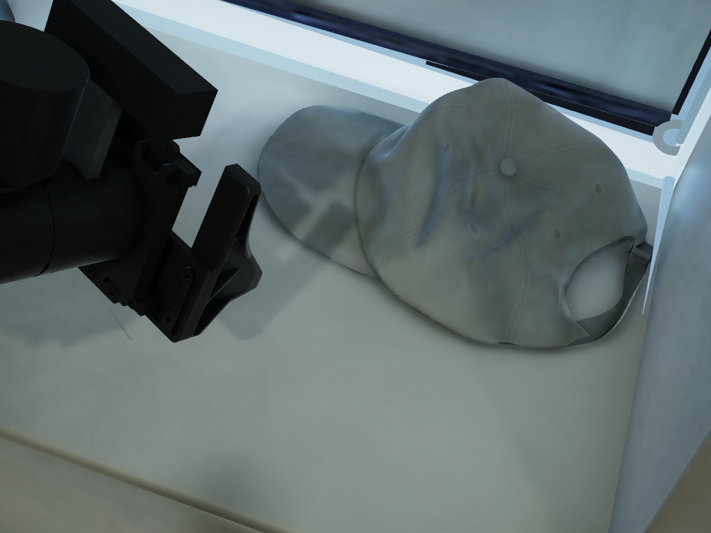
A string stretched from the light grey cap @ <513, 241> to the surface at <203, 251> would measure 250 millimeters.
The surface at <457, 500> and the surface at <275, 207> differ in depth, and the closer of them is the surface at <457, 500>.
The distance between the lens and the surface at <399, 390> is 731 millimeters.
